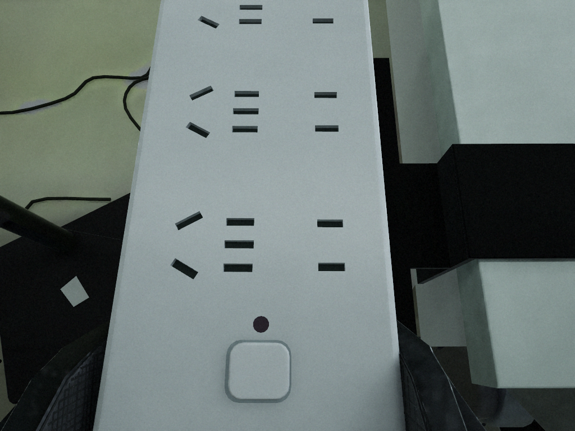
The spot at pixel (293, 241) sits 10 centimetres from the camera.
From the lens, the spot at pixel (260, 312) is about 9 centimetres away.
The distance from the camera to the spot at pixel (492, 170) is 16 centimetres.
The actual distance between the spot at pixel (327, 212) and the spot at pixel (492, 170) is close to 9 centimetres.
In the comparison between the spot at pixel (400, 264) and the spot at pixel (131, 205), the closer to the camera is the spot at pixel (131, 205).
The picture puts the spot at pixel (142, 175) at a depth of 11 centimetres.
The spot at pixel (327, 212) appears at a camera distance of 10 centimetres.
